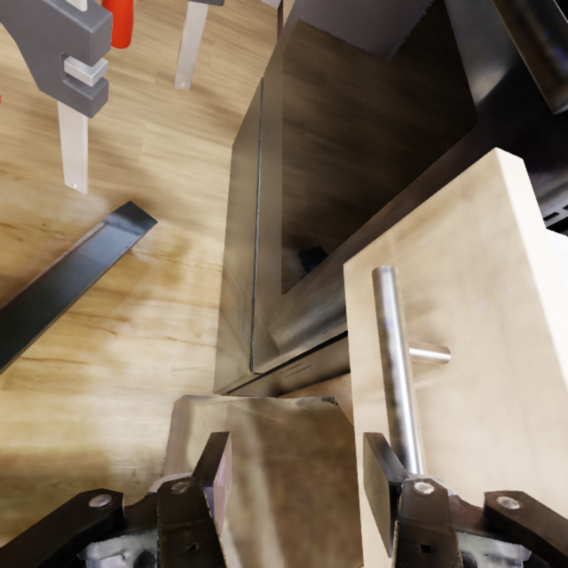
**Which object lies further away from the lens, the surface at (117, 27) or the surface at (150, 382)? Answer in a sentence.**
The surface at (150, 382) is farther.

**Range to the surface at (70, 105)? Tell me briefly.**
Depth: 23.2 cm.

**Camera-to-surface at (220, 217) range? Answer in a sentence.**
It's about 106.6 cm away.

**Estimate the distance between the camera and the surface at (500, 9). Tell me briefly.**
About 23.9 cm.

